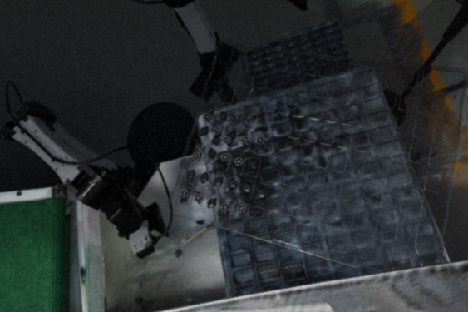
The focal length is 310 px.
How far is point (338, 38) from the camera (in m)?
1.284
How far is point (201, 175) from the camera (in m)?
0.668
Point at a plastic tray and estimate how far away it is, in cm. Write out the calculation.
Location: (319, 147)
Edges: (187, 138), (452, 176)
Span in pixels = sqrt((452 - 187)**2 + (176 - 138)**2) = 268 px
Real span ~ 52.4 cm
Distance = focal length * real span / span in pixels = 310 * 52.4 / 268 = 60.6 cm
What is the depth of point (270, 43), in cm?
135.0
